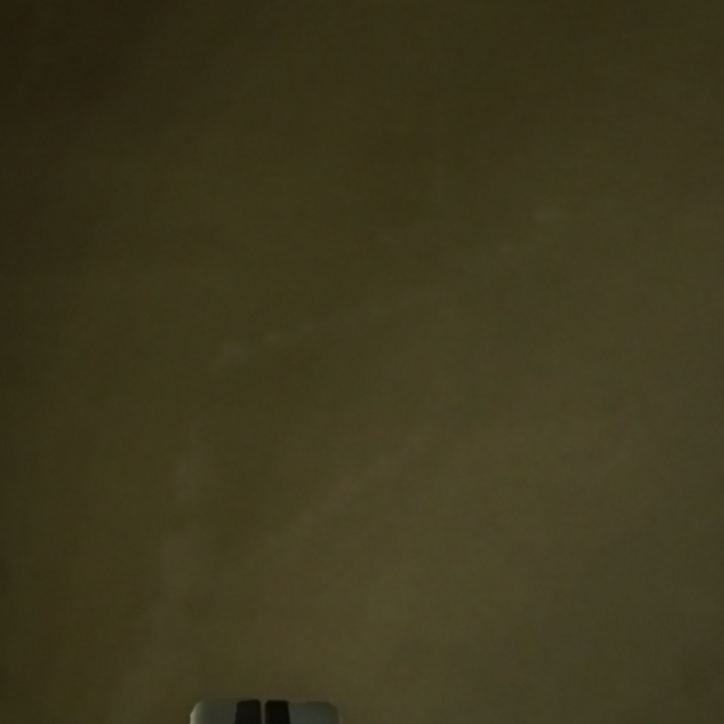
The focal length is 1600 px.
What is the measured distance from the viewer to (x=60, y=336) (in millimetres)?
267

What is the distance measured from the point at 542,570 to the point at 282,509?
40mm

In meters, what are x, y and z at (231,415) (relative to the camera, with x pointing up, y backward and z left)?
(-0.008, -0.249, 0.020)

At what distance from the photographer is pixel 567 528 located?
226 millimetres

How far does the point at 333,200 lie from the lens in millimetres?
276

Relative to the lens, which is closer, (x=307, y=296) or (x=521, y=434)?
(x=521, y=434)

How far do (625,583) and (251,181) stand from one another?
105mm

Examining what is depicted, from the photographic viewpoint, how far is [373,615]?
222 mm

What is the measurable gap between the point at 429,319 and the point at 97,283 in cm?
6.0

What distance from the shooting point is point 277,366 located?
0.25 metres

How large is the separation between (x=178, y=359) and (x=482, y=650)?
74mm

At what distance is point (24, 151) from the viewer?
0.30 m

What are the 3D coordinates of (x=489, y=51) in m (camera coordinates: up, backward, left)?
(0.056, -0.295, -0.023)

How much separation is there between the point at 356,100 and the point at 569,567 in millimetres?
108

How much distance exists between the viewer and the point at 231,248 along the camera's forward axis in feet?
0.90

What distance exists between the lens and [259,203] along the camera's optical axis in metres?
0.28

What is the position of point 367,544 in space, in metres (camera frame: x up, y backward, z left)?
(-0.026, -0.229, -0.001)

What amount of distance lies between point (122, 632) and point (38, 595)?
0.051ft

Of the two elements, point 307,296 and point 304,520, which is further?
point 307,296

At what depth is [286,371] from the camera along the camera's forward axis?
0.25 m
